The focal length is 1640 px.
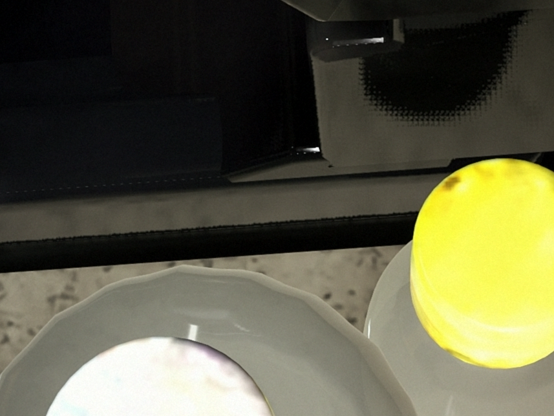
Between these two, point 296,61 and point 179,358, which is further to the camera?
point 296,61

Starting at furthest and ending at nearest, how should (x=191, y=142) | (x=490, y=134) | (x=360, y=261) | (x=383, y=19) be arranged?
(x=360, y=261) → (x=191, y=142) → (x=490, y=134) → (x=383, y=19)

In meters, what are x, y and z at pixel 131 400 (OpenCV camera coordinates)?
(-0.024, 0.032, 0.272)

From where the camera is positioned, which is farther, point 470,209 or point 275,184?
point 275,184

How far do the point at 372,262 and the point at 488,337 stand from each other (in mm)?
205

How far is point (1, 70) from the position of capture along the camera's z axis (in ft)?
1.532

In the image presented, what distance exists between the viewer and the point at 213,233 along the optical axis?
1.614 feet

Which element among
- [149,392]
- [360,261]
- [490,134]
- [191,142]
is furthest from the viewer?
[360,261]

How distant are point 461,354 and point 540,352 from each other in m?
0.015

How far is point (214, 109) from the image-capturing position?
1.463 ft

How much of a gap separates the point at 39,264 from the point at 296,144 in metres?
0.121

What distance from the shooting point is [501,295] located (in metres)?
0.285

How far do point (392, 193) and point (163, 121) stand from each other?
67 millimetres

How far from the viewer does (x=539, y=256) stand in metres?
0.287

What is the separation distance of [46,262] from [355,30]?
0.185 m

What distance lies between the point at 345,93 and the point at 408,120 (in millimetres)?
26

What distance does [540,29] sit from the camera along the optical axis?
1.159ft

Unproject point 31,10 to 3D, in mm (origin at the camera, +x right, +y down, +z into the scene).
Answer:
(-70, -57, 472)

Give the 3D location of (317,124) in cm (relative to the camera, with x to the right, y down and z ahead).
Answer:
(1.0, -2.1, 40.8)

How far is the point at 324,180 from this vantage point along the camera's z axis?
444mm

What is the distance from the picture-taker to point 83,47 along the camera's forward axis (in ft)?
1.535

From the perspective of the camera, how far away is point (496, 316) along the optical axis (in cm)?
28.4
